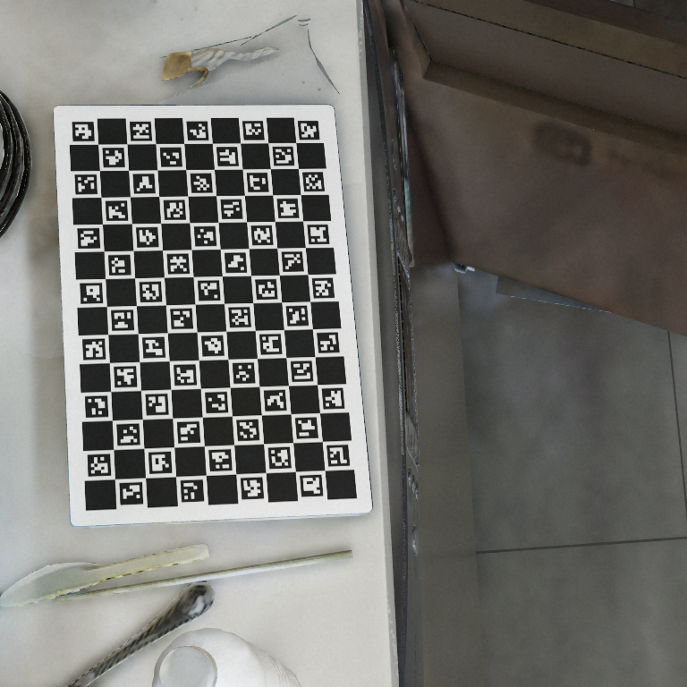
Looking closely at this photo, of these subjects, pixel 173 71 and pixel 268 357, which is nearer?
pixel 268 357

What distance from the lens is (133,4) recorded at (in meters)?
1.369

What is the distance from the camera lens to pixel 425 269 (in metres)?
1.688

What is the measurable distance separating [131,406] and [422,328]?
0.448 m

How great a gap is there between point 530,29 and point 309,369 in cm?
35.0

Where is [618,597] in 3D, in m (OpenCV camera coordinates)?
(0.307, 0.283, 2.042)

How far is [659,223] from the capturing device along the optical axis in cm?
170.4

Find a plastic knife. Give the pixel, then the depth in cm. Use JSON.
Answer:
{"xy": [34, 589], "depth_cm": 124.3}

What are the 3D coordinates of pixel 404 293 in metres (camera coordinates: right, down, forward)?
(0.046, -0.037, 1.362)

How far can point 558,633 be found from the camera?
204.0cm

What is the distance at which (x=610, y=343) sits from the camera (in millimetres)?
2129

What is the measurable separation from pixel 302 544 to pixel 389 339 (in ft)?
0.556

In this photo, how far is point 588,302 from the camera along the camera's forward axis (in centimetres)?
203.0

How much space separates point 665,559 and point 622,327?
0.906 ft

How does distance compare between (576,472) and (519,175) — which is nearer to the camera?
(519,175)

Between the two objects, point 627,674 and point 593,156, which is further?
point 627,674

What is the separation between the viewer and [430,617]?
1.460 metres

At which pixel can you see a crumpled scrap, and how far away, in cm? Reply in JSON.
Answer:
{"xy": [276, 65], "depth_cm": 133.3}

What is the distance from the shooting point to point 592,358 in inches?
83.75

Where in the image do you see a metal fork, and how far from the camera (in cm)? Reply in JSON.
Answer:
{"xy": [183, 607], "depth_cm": 122.1}

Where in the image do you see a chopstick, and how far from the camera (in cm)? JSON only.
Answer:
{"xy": [289, 563], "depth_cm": 121.8}
